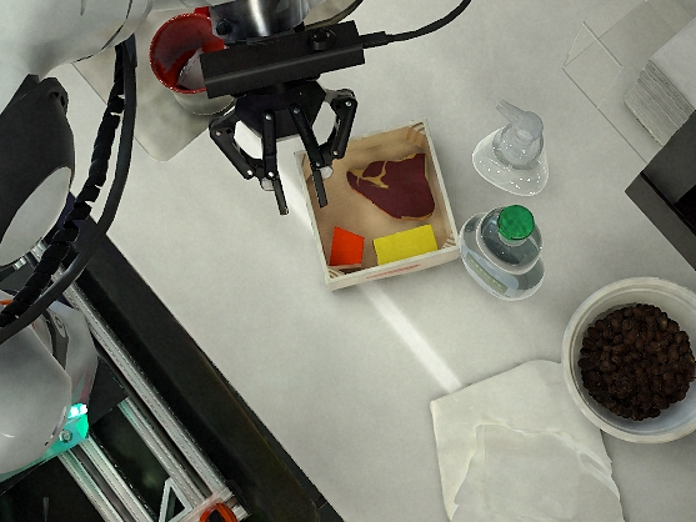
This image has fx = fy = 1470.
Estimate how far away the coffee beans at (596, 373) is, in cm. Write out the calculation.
True size ≈ 3.5 cm
Opposite edges: (582, 379), (615, 365)
Apparent size = √((615 − 582)² + (379 − 365)²) = 36 px
Depth = focal length × true size ÷ apparent size = 1470 × 3.5 ÷ 36 = 142.9 cm
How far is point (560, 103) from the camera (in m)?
1.47
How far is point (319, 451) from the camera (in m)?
1.43
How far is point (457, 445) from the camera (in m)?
1.42
